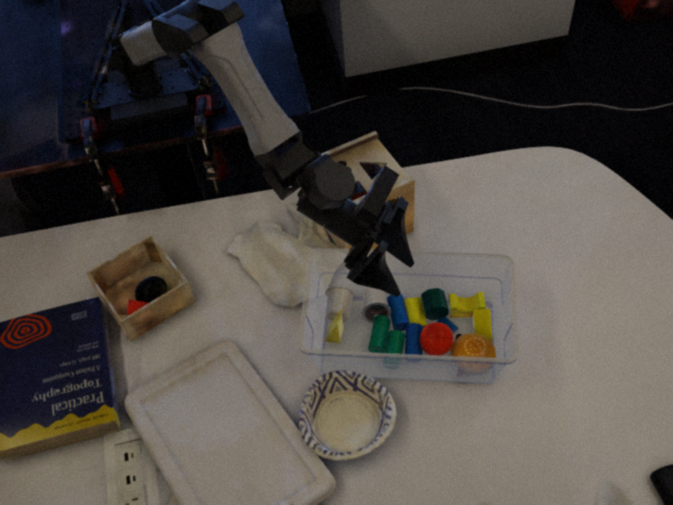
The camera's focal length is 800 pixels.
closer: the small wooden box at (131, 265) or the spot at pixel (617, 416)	the spot at pixel (617, 416)
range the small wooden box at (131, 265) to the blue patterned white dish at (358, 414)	50 centimeters
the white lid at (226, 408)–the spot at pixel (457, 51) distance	186 centimeters
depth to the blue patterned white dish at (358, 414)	126 centimeters
